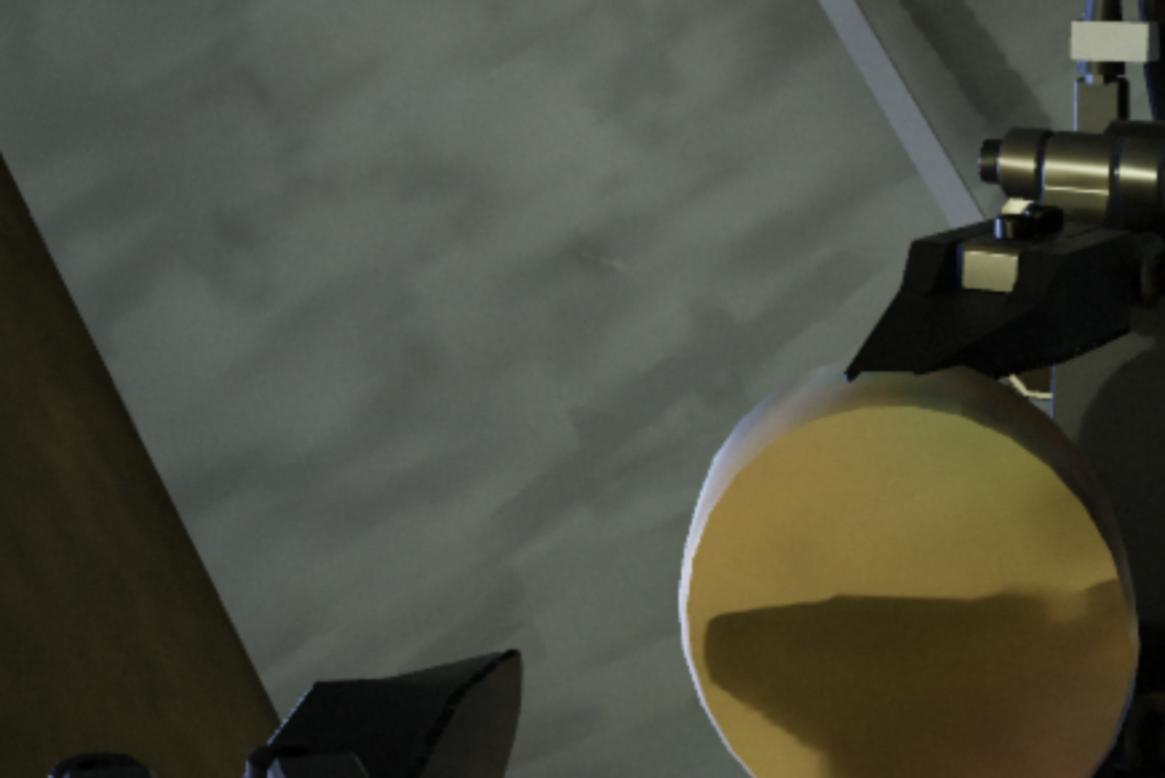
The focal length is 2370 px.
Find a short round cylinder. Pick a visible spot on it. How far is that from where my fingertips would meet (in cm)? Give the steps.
Where the fingertips would meet: pixel (882, 693), depth ≈ 23.4 cm
Short round cylinder: pixel (883, 677), depth ≈ 25.6 cm
Ahead = object depth − fingertip depth = 25.6 − 23.4 = 2.2 cm
Right of the fingertips ≈ 0.2 cm
Down from the fingertips ≈ 0.4 cm
Distance = √(ahead² + right² + down²) = √(2.2² + 0.2² + 0.4²) = 2.2 cm
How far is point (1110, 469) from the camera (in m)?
0.342
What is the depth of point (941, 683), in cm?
25.6
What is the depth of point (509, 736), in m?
0.225
